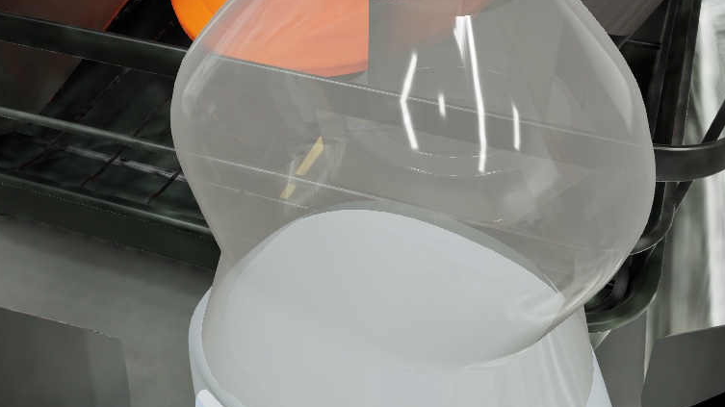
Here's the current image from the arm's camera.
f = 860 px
- distance camera the spot at 64,254
Use millimeters.
= 348
- How far does the spot at 133,192 lie from the point of view of this shot (millimeters)?
= 345
- What's the depth of the spot at 720,99 in this frame (millimeters)?
= 428
